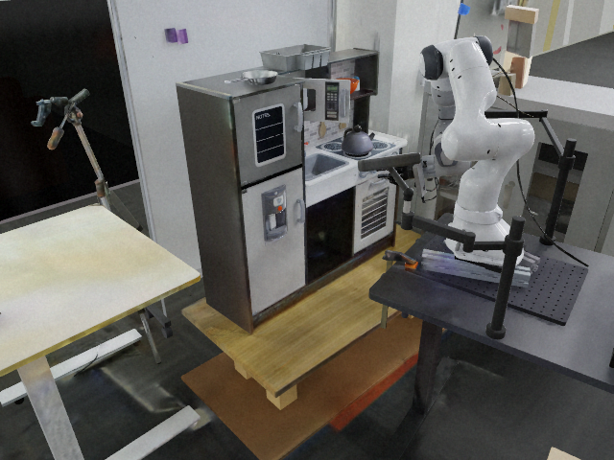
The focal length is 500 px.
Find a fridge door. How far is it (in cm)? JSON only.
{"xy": [275, 143], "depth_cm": 164.4}
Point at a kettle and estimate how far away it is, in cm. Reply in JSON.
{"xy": [361, 145], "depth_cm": 201.3}
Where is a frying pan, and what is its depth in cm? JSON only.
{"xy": [259, 75], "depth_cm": 166.8}
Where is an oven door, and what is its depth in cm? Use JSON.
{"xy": [374, 195], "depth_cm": 217.6}
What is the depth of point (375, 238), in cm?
229.4
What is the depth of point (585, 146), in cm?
191.5
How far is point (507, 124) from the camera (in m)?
1.332
